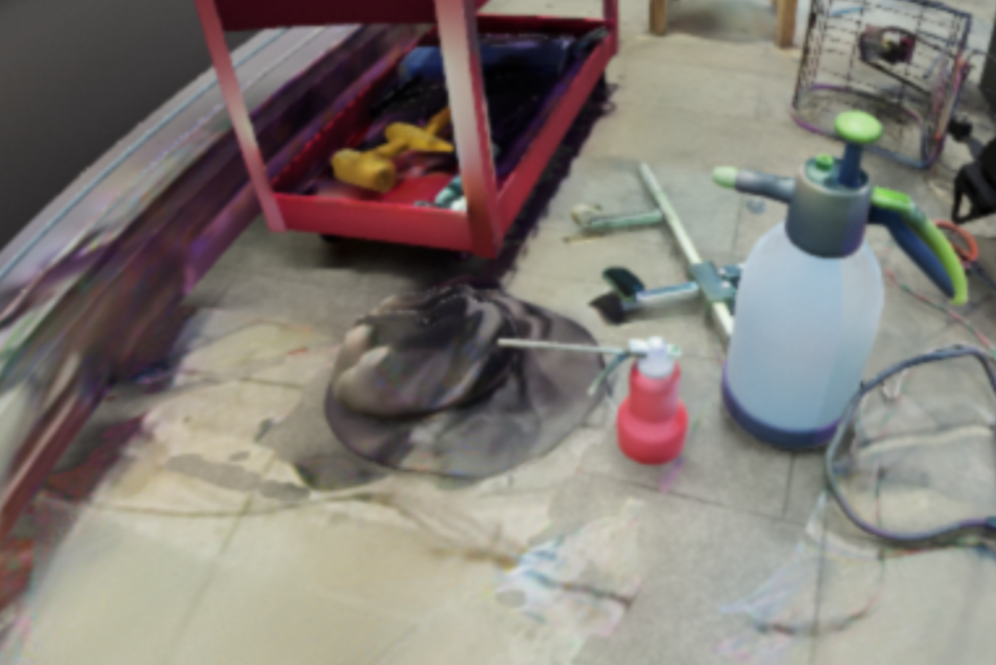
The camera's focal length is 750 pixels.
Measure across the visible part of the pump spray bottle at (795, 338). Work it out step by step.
Actual size: about 13.9 cm
Edge pixels: (733, 326), (870, 353)
Size in pixels = sqrt((870 - 733)^2 + (353 - 326)^2) = 140 px
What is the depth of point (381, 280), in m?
0.99
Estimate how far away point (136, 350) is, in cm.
91.8
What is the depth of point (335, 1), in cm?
67.4
